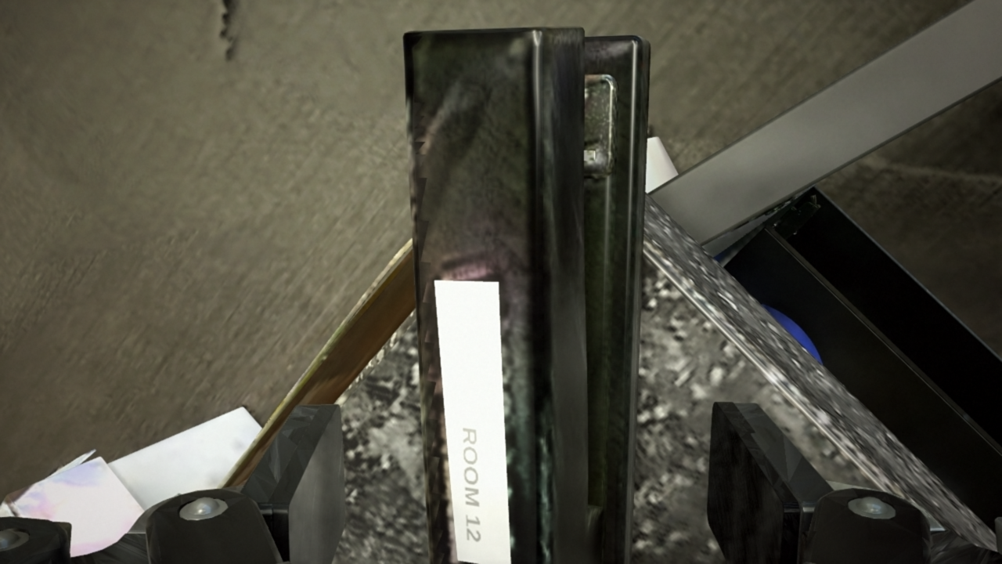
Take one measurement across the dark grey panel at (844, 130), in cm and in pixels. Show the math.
Real size ≈ 1.9 cm
Endpoints: (820, 89), (861, 158)
Apparent size = √((861 - 820)² + (158 - 89)²) = 80 px
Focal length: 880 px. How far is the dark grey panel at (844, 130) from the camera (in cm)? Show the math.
Depth = focal length × real size / apparent size = 880 × 1.9 / 80 = 20.9 cm
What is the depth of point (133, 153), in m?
1.391
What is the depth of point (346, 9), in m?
1.199
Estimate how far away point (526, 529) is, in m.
0.166
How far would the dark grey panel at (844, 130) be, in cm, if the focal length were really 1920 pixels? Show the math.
Depth = focal length × real size / apparent size = 1920 × 1.9 / 80 = 45.6 cm
